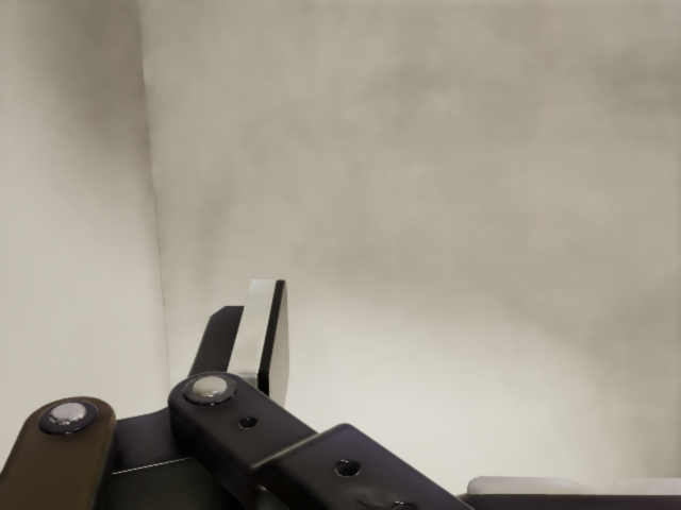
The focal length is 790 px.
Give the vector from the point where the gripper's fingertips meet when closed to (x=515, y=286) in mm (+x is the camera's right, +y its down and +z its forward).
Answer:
(4, -2, -5)

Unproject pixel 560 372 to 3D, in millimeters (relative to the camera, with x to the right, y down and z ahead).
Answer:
(45, 24, 163)

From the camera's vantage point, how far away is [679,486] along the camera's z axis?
0.314 ft

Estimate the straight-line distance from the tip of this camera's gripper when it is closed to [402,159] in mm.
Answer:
35

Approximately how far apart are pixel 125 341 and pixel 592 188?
281mm

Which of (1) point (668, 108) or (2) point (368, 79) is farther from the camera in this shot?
(2) point (368, 79)

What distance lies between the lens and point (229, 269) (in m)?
0.21

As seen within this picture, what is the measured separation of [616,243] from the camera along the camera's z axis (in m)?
0.15

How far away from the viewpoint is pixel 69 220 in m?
0.38

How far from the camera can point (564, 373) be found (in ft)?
0.53

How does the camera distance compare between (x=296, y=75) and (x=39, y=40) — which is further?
(x=39, y=40)

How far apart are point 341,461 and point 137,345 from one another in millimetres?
301

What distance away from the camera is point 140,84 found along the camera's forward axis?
0.32 metres

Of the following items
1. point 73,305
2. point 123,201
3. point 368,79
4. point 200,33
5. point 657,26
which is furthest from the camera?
point 73,305

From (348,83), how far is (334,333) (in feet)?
0.21

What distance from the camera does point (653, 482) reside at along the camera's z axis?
96mm

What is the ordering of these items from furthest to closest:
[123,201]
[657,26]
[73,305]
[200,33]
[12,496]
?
[73,305], [123,201], [200,33], [657,26], [12,496]

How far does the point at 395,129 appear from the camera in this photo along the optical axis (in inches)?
6.67

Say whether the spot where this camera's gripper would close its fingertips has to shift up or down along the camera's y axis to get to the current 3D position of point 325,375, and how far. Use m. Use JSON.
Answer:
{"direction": "down", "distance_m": 0.023}

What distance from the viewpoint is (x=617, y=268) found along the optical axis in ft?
0.49

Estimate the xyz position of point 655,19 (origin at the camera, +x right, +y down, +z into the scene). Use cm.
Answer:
(5.3, -3.9, 13.2)

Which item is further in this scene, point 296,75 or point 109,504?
point 296,75

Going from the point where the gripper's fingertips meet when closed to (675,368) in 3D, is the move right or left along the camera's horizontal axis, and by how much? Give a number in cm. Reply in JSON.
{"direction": "right", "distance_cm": 3.0}

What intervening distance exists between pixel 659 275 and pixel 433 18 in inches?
2.58

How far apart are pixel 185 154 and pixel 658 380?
129 millimetres

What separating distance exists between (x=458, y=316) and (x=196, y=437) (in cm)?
8.5

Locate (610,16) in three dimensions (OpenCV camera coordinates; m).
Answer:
(0.046, -0.041, 0.136)
